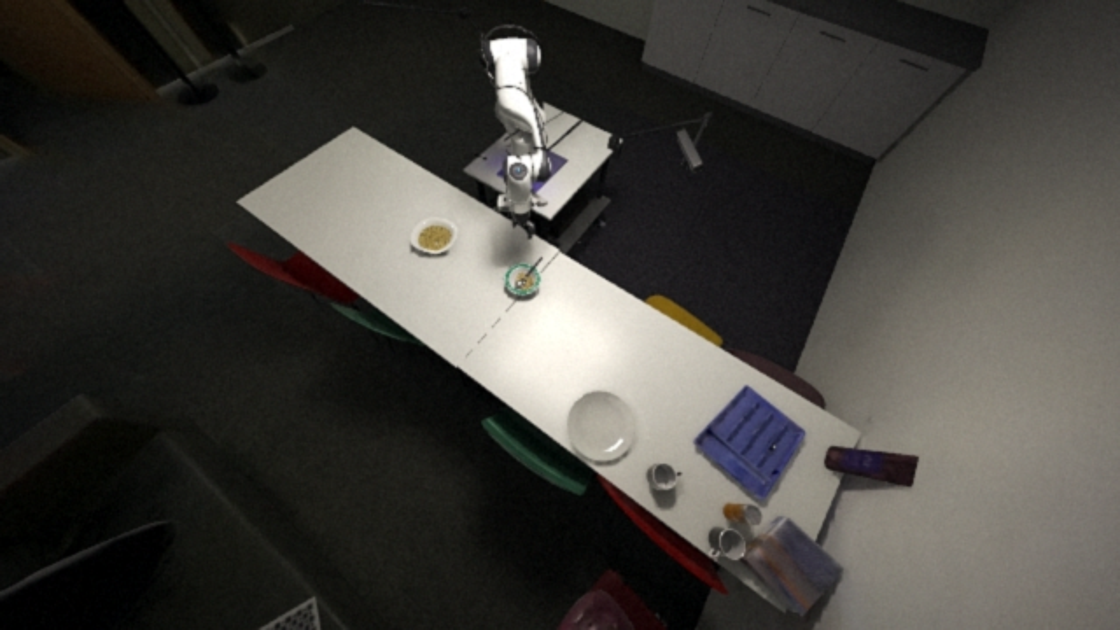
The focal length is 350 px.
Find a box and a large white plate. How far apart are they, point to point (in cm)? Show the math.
Box: pixel (812, 567), depth ≈ 114.8 cm
Large white plate: pixel (588, 420), depth ≈ 138.2 cm
Offset across the image ≈ 82.2 cm
Depth offset = 138.2 - 114.8 = 23.4 cm
Total distance = sqrt(offset across the image^2 + depth offset^2) = sqrt(82.2^2 + 23.4^2) = 85.5 cm
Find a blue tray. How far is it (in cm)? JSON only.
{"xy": [739, 443], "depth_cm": 137.3}
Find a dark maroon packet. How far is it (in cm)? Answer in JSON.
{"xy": [907, 466], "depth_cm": 115.0}
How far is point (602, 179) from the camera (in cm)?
234.4
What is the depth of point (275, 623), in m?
1.315
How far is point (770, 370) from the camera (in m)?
1.805
